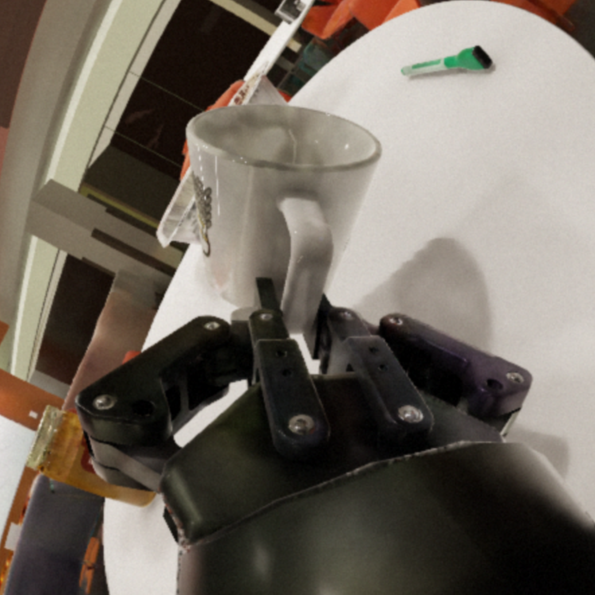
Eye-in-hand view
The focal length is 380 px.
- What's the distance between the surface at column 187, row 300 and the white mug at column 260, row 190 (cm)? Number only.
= 55.3
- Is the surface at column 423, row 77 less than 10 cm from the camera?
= No
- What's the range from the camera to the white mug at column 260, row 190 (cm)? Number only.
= 13.9
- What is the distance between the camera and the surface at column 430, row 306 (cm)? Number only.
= 20.7
